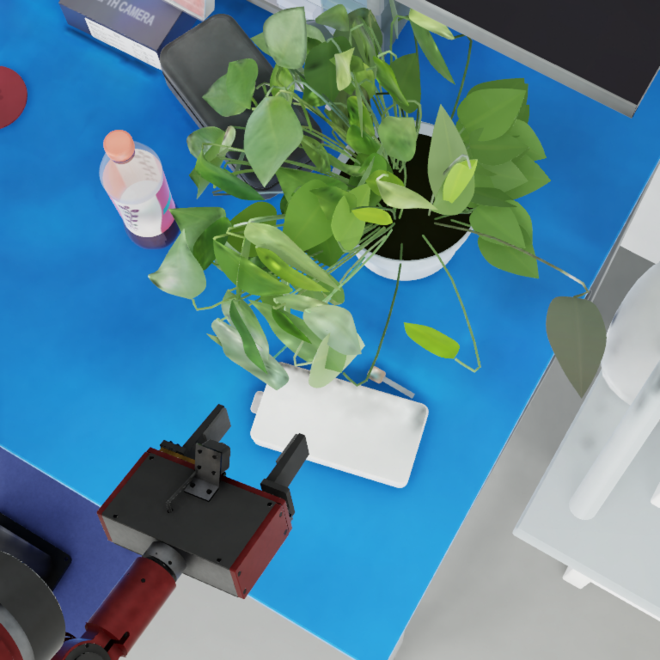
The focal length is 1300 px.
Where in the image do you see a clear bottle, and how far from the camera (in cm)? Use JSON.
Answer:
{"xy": [136, 203], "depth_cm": 137.5}

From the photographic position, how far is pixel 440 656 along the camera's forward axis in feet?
6.938

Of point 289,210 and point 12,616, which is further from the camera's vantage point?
point 289,210

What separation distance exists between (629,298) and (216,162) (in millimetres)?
468

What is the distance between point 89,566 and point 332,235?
1043 mm

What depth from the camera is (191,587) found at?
2.163m

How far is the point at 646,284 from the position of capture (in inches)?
54.63

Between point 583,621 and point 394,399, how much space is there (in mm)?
874

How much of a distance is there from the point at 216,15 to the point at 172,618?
1.055 metres

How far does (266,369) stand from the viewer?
1351 mm

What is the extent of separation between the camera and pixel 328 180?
4.285 ft

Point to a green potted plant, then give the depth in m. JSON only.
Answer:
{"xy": [424, 192], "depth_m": 1.427}

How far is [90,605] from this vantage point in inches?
83.90

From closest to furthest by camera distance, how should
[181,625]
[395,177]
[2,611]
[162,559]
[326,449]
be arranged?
[2,611] < [162,559] < [395,177] < [326,449] < [181,625]

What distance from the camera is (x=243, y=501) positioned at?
114.7 cm

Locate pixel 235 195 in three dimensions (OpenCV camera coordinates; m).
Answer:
(-0.099, -0.141, 1.365)

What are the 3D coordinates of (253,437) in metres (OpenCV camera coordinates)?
(-0.084, 0.117, 1.418)

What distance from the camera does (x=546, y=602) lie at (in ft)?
6.998

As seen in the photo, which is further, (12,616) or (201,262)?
(201,262)
